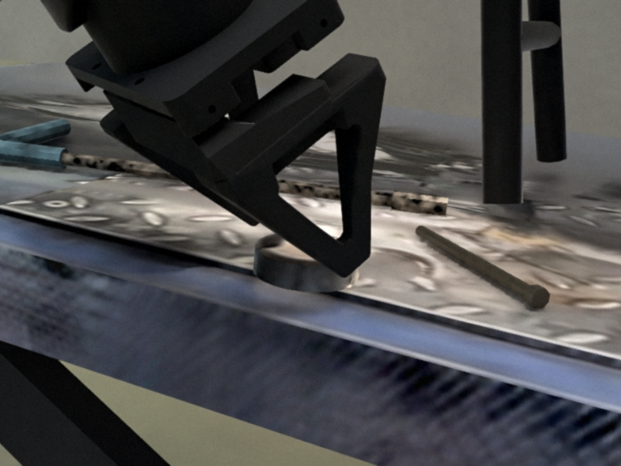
Query: What's the depth to the long thin bolt seen at 541,296?
Options: 0.319 m | 0.149 m
Result: 0.319 m
Query: What's the depth to pixel 432,280?
Options: 0.173 m | 0.690 m | 0.345 m
Result: 0.345 m
Query: What's the depth to pixel 265,245?
Options: 0.164 m | 0.081 m | 0.329 m | 0.040 m
Result: 0.329 m
